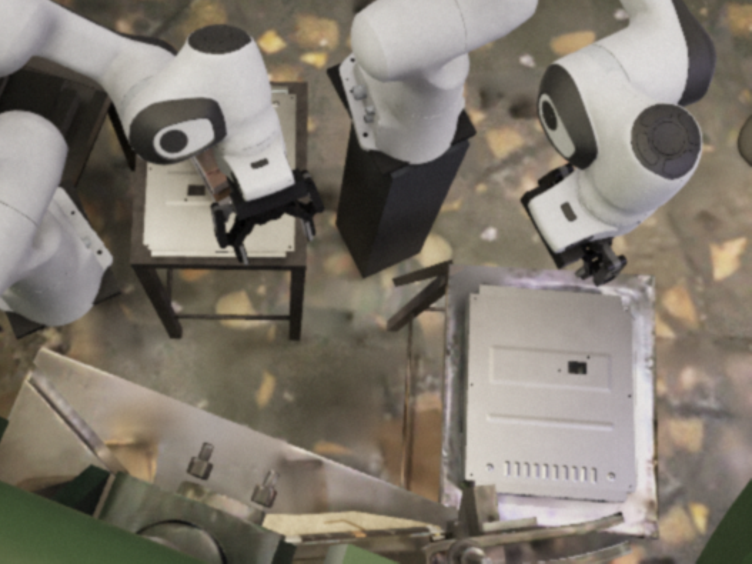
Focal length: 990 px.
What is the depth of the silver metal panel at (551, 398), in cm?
145.1
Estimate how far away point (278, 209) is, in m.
1.283
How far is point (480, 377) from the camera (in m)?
1.448
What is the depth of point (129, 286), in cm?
216.9
